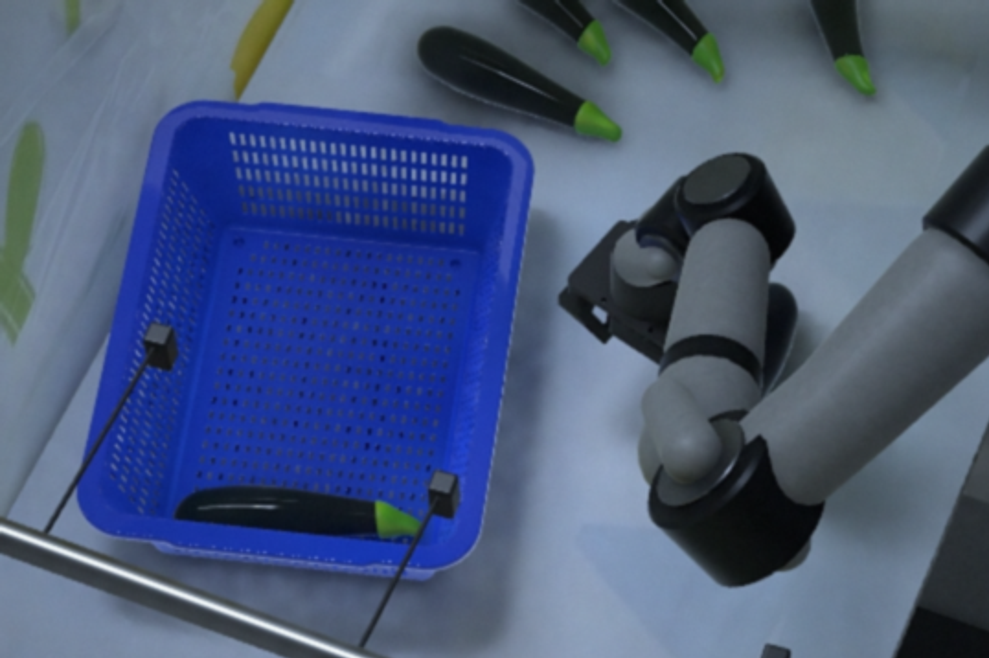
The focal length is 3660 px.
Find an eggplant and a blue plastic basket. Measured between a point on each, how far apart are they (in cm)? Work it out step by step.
Eggplant: at (504, 85), depth ≈ 277.9 cm
Blue plastic basket: at (471, 451), depth ≈ 252.9 cm
Gap across the image ≈ 27.0 cm
Depth gap = 277.9 − 252.9 = 25.0 cm
Total distance = √(gap across the image² + depth gap²) = √(27.0² + 25.0²) = 36.8 cm
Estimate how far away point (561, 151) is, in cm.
278.9
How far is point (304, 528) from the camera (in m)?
2.583
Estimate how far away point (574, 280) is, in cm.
250.2
